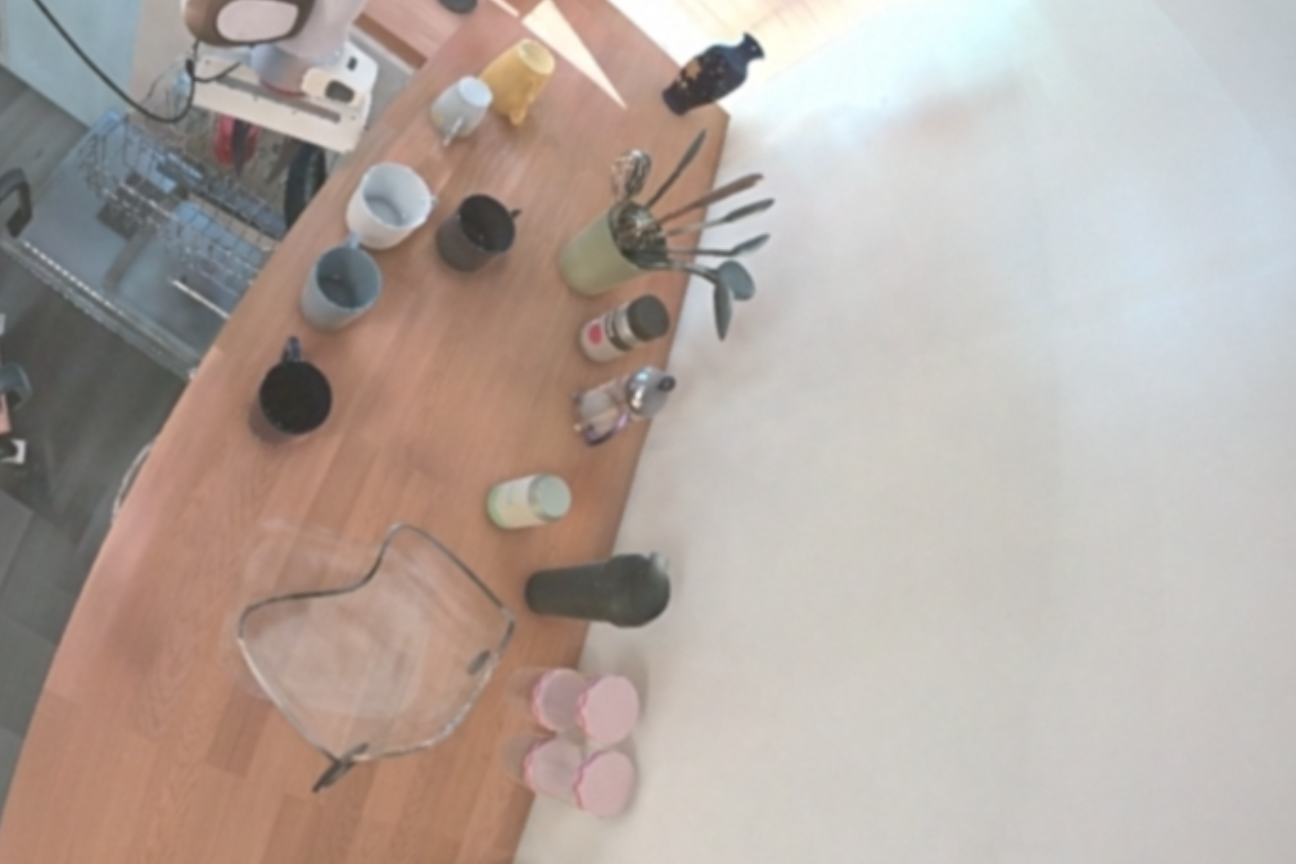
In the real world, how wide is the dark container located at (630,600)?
around 75 mm
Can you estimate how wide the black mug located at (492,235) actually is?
around 121 mm
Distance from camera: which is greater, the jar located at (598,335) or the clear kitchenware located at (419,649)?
the jar
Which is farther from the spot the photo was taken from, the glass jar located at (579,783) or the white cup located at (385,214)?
the white cup
